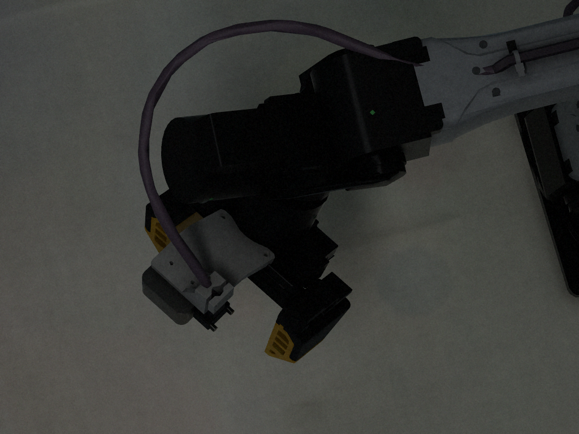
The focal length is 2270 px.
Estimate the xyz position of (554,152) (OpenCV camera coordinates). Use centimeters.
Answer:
(20.3, -4.9, 174.0)

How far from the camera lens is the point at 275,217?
154.4cm

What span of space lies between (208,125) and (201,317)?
0.510ft

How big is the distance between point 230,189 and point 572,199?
383mm

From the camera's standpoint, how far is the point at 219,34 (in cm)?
145.3

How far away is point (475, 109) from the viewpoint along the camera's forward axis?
4.733ft

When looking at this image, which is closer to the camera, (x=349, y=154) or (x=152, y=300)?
(x=349, y=154)

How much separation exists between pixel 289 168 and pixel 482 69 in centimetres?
13.9

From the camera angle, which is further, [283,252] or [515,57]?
[283,252]

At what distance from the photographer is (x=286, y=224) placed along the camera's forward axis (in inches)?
60.94

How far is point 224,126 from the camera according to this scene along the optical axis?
4.761ft

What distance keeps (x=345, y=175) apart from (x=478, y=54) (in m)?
0.12

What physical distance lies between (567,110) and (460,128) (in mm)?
279

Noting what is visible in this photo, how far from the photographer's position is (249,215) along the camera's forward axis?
1.55m

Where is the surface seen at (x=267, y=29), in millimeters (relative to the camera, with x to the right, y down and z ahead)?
(-14, -120, 1450)

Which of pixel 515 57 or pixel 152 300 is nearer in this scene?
pixel 515 57

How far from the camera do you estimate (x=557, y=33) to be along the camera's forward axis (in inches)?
57.04

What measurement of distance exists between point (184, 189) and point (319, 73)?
117mm

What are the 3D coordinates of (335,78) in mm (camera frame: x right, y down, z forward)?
(29, -88, 1449)

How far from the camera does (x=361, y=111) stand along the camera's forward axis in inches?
56.74

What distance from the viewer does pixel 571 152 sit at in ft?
5.64
